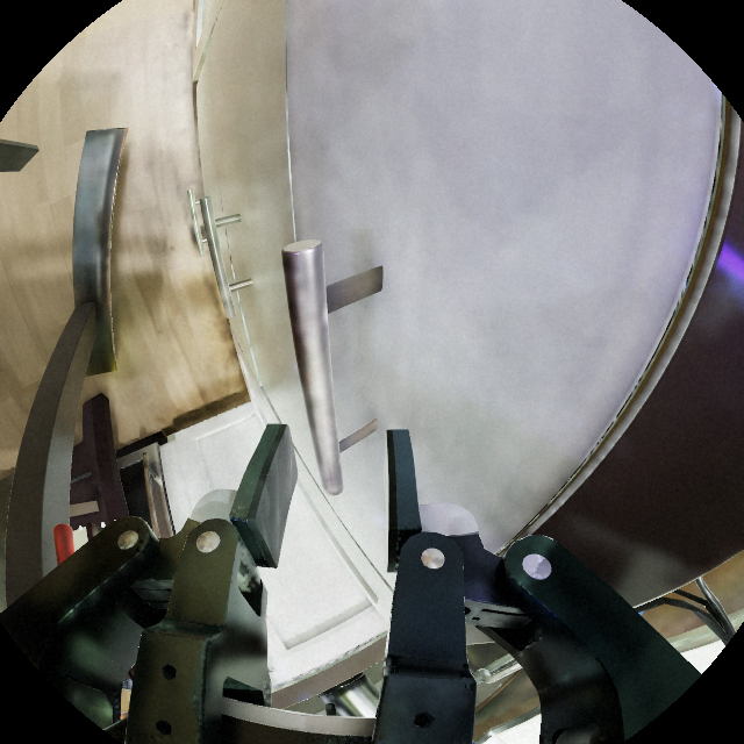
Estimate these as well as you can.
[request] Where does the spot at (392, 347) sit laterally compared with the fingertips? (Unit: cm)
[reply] right 1.8 cm
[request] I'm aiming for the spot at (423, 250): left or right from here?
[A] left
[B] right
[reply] [B] right
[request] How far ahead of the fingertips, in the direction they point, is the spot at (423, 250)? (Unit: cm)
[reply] 1.3 cm
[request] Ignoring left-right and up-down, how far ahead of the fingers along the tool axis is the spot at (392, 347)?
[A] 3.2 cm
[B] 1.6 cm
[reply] [A] 3.2 cm
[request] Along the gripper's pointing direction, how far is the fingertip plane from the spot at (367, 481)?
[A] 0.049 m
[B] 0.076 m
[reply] [B] 0.076 m
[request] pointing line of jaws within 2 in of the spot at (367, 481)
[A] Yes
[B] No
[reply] [B] No
